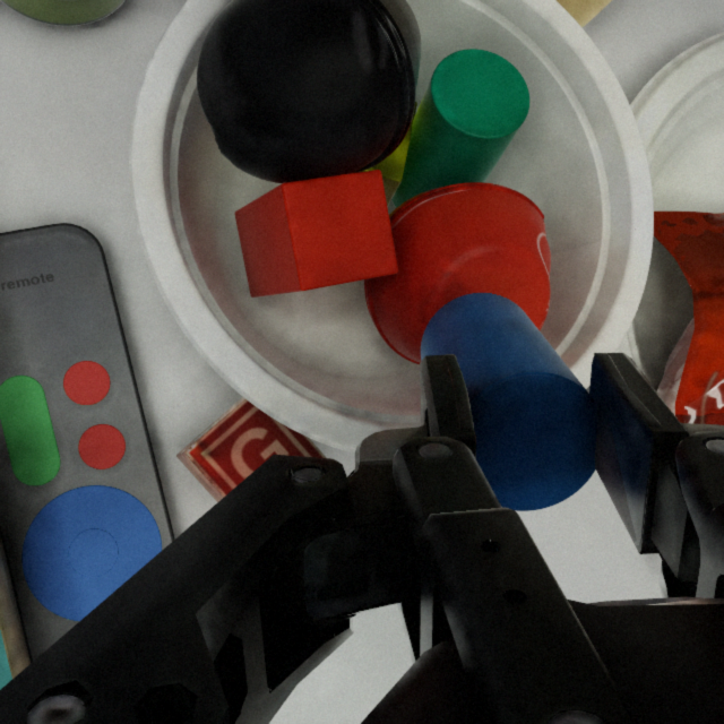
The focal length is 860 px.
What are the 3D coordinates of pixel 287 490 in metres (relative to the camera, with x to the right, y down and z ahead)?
(-0.010, 0.017, 0.114)

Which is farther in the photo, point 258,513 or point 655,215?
point 655,215

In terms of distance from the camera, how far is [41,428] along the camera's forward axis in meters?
0.251

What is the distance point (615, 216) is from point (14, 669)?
211 millimetres

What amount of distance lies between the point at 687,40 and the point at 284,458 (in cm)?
30.6

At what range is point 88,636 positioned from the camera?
0.088 metres

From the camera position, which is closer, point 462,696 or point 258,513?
point 462,696

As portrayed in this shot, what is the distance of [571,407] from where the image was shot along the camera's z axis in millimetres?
162

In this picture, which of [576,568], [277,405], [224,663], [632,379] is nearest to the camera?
[224,663]

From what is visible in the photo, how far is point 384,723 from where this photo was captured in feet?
0.267

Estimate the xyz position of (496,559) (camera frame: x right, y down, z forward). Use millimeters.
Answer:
(14, 21, 92)

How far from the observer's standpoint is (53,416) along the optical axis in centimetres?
25.2

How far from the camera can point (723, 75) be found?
332 mm

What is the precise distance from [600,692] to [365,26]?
17.5 centimetres

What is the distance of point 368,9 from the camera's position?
0.687ft

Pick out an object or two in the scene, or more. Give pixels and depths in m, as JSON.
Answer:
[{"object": "red block", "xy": [292, 250], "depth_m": 0.225}]

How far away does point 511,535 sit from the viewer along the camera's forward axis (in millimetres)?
97

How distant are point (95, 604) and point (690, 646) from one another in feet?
0.652
